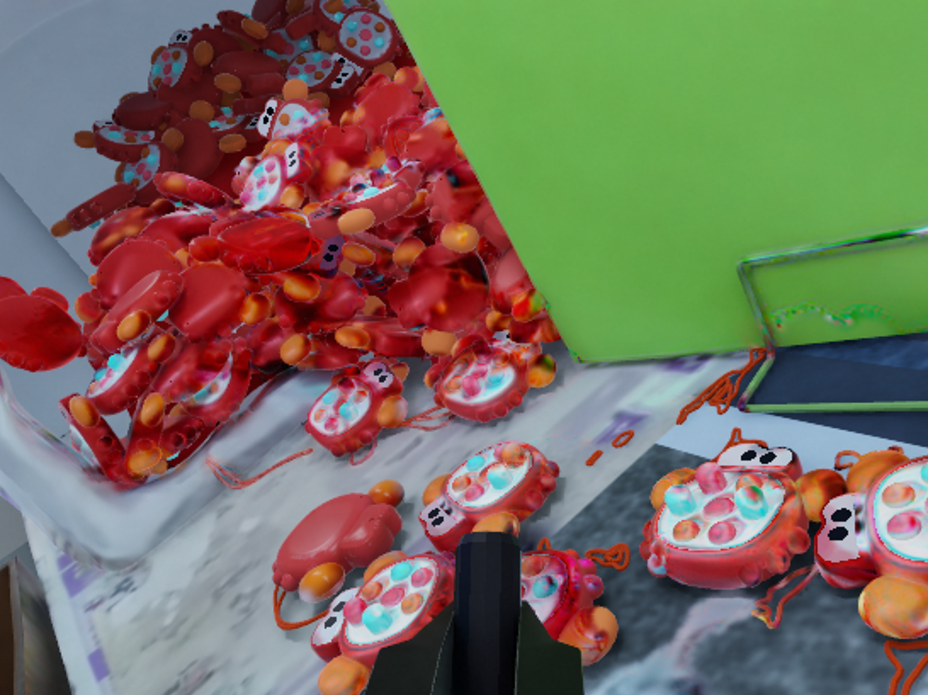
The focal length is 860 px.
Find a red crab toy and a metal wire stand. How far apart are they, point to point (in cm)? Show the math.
Red crab toy: at (378, 400), depth: about 79.1 cm
Metal wire stand: at (923, 230), depth: about 48.6 cm
Difference across the image: about 37.8 cm
Depth difference = 79.1 - 48.6 = 30.5 cm
Distance = sqrt(difference across the image^2 + depth difference^2) = sqrt(37.8^2 + 30.5^2) = 48.6 cm
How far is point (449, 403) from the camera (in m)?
0.72
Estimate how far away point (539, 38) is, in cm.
55.3
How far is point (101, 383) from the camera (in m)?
0.78
